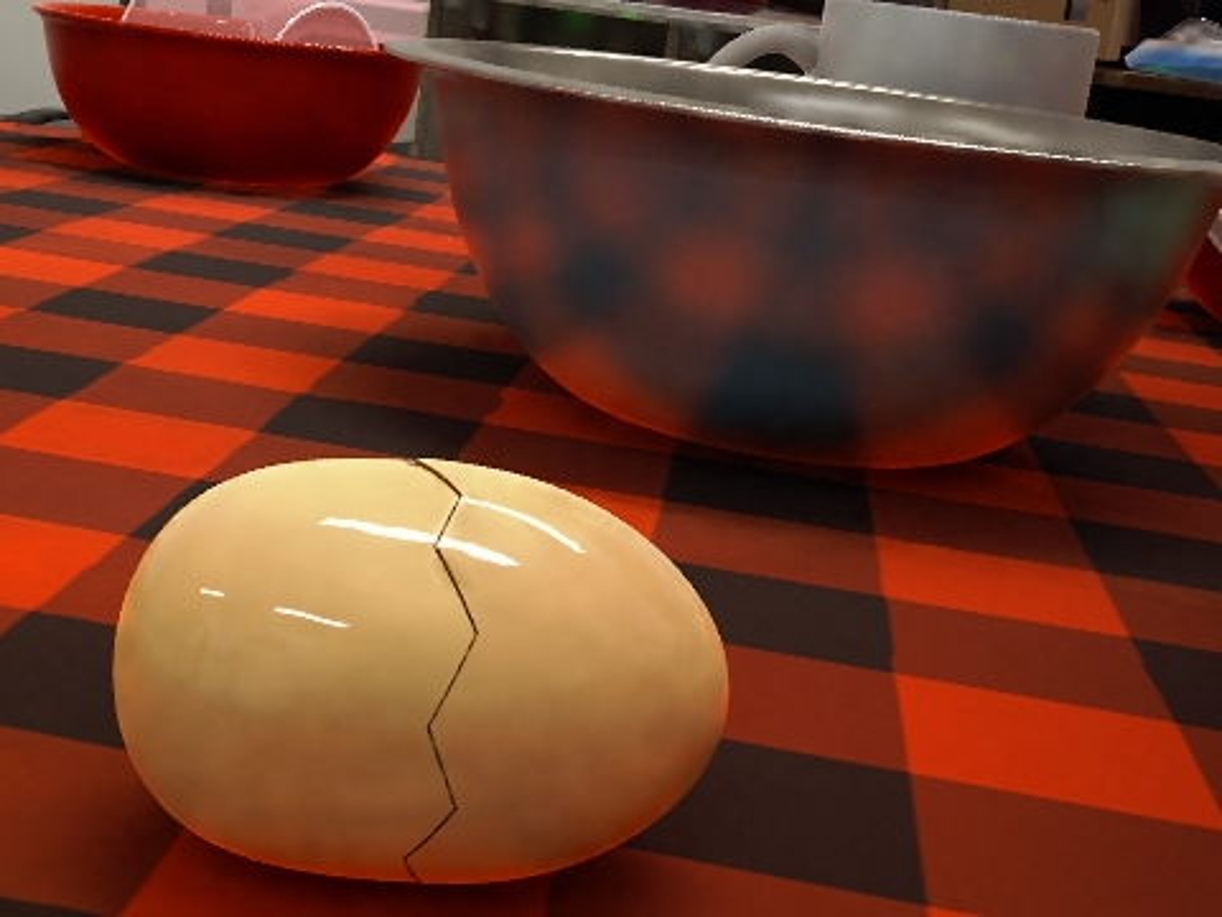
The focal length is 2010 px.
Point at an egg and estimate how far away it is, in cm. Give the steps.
Location: (625, 661)
Opposite edges: (564, 868), (573, 494)
Span in the image = √((573 − 564)² + (868 − 494)²) = 374 px
Real span ≈ 3.8 cm
Distance = focal length × real span ÷ span in the image = 2010 × 3.8 ÷ 374 = 20.4 cm
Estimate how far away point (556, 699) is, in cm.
19.3
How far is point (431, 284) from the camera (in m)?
0.60
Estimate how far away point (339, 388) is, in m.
0.45
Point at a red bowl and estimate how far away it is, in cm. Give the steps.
Location: (301, 113)
Opposite edges: (53, 77), (399, 127)
Span in the image = √((399 − 53)² + (127 − 77)²) = 350 px
Real span ≈ 13.5 cm
Distance = focal length × real span ÷ span in the image = 2010 × 13.5 ÷ 350 = 77.5 cm
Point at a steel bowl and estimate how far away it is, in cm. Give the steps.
Location: (647, 245)
Opposite edges: (458, 221), (1157, 317)
Span in the image = √((1157 − 458)² + (317 − 221)²) = 706 px
Real span ≈ 14.6 cm
Distance = focal length × real span ÷ span in the image = 2010 × 14.6 ÷ 706 = 41.6 cm
